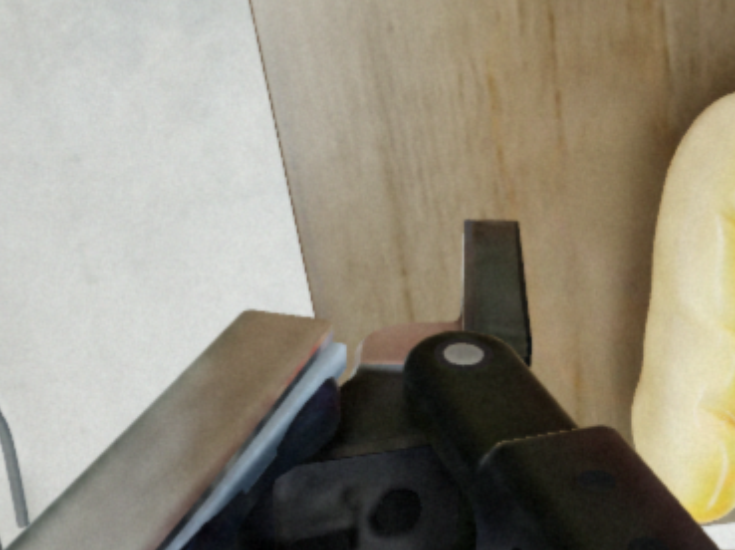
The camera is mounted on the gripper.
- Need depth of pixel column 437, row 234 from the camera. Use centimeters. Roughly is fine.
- Looks like 27 centimeters.
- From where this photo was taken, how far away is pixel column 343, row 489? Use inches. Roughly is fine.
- About 5 inches.
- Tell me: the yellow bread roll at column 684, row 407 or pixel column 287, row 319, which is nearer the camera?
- Pixel column 287, row 319.
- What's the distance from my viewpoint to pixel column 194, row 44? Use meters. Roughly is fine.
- About 0.99 meters from the camera.
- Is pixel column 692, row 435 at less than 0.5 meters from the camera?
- yes
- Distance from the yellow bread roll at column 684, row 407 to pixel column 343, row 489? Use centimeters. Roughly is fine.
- Estimated: 15 centimeters.
